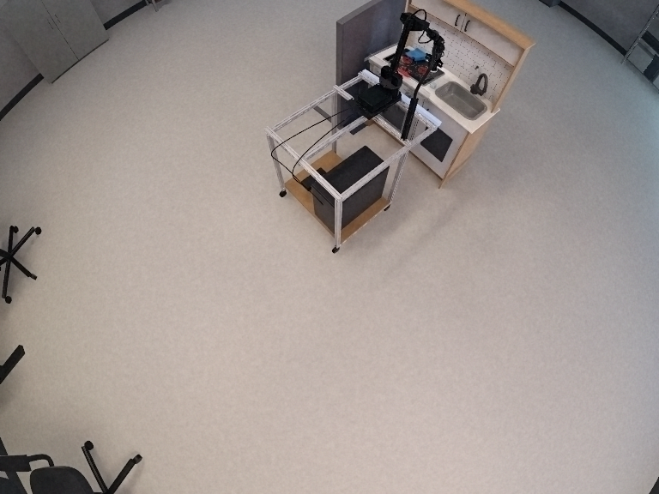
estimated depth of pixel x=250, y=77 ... 2.1 meters
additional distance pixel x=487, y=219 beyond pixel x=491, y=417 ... 0.4 meters
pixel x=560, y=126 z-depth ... 2.0 meters
